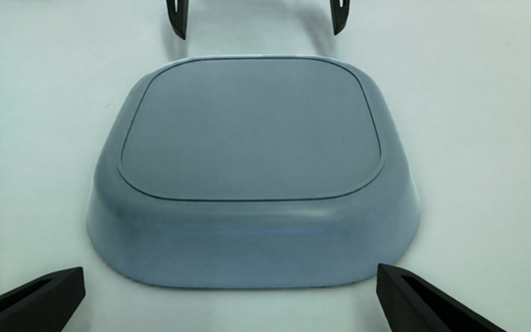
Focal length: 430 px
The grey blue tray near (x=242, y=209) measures 4.4 in across.
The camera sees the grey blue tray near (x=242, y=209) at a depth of 5.3 in.
